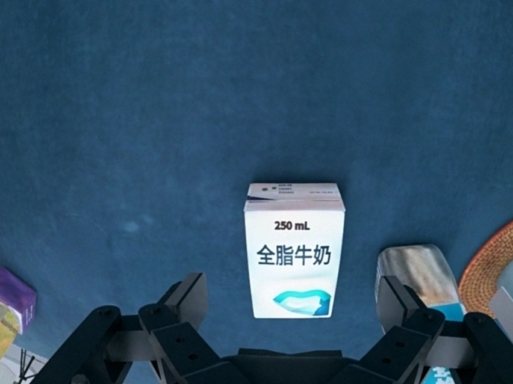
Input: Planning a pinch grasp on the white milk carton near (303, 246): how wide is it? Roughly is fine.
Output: 6 centimetres
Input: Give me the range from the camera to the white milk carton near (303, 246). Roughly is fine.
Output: 21 centimetres
